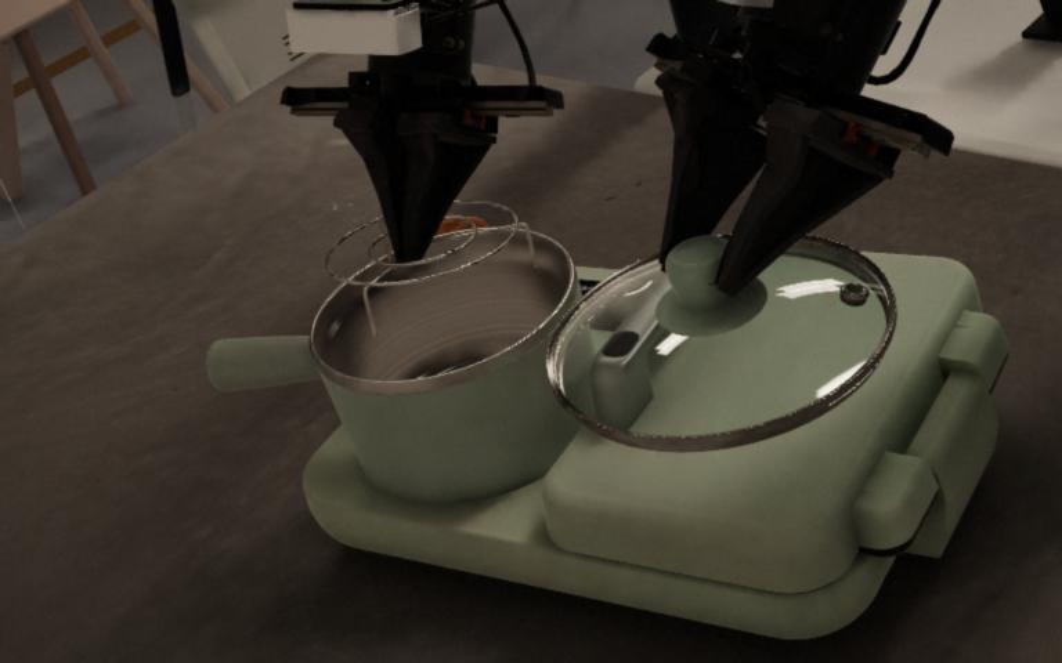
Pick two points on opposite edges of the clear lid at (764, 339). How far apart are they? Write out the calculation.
Real size ≈ 15.6 cm
Endpoints: (547, 353), (894, 331)
Size in pixels = √((894 − 547)² + (353 − 331)²) = 348 px
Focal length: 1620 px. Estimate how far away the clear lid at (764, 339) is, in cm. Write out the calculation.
Depth = focal length × real size ÷ size in pixels = 1620 × 15.6 ÷ 348 = 72.6 cm
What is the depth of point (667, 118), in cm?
136.9
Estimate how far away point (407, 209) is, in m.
0.881
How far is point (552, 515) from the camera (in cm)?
83.8
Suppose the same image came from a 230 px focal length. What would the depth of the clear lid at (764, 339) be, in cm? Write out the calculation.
Depth = focal length × real size ÷ size in pixels = 230 × 15.6 ÷ 348 = 10.3 cm
